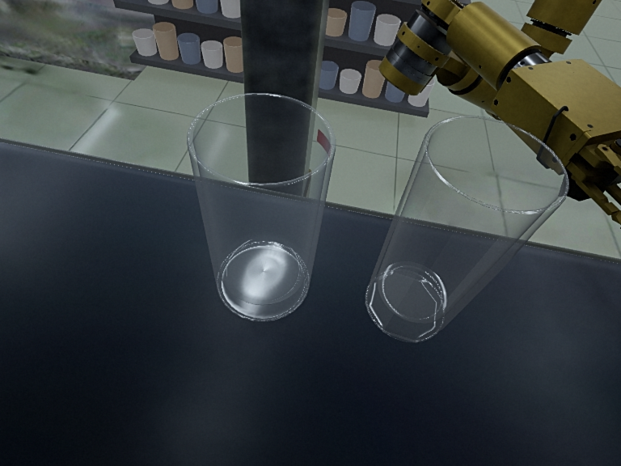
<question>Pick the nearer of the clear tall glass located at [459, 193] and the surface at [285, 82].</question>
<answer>The clear tall glass located at [459, 193]</answer>
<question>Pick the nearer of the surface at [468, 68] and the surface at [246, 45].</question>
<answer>The surface at [468, 68]</answer>
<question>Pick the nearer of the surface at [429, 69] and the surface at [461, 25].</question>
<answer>The surface at [461, 25]</answer>
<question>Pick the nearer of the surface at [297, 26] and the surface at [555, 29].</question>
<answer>The surface at [555, 29]</answer>
